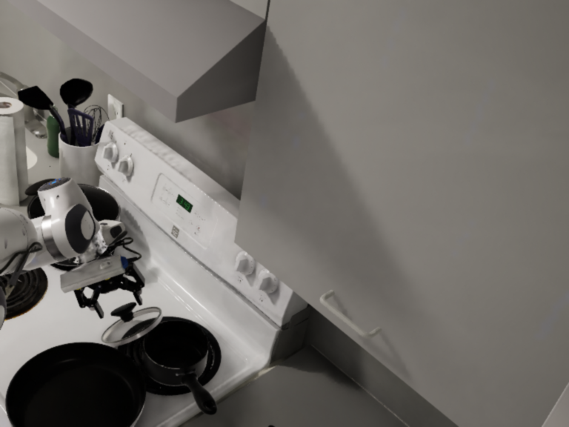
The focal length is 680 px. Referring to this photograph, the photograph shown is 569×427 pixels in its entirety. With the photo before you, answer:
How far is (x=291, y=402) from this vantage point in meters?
1.50

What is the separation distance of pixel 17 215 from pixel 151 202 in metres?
0.66

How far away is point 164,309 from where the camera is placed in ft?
5.50

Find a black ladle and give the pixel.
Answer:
[70,95]

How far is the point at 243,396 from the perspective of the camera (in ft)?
4.91

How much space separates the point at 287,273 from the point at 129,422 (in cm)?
53.2

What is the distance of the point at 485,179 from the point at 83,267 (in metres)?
0.91

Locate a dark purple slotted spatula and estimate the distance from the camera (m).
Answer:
[81, 141], 1.891 m

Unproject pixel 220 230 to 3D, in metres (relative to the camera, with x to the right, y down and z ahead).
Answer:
(-0.150, 0.039, 1.585)

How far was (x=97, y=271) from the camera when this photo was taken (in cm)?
138.1

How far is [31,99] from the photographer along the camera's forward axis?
1838mm

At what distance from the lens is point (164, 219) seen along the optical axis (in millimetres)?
1710

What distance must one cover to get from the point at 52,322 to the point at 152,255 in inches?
12.89

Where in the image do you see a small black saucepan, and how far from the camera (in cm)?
[170, 349], 155.7 cm

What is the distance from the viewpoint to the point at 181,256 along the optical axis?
5.648 ft

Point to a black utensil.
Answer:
(37, 101)

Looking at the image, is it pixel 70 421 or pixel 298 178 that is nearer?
pixel 298 178

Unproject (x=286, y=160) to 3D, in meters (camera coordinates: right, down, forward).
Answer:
(0.003, -0.081, 1.028)

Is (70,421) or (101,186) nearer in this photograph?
(70,421)

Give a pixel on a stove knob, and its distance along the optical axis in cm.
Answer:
(124, 167), 176.7 cm

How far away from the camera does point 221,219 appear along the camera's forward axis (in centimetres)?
158.0

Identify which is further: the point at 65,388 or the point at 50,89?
the point at 50,89

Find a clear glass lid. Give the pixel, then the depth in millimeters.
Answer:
(121, 330), 1514 millimeters
